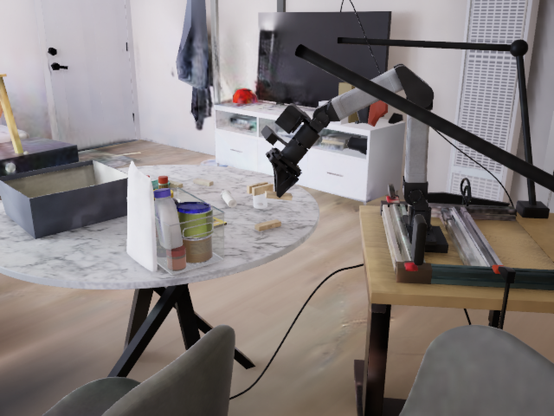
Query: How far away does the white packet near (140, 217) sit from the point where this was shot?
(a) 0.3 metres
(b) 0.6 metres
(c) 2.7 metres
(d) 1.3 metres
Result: (d)
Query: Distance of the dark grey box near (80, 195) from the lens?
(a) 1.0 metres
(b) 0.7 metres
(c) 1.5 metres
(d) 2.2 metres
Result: (c)
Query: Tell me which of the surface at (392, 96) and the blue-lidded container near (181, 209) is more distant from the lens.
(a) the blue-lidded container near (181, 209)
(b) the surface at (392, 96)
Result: (a)
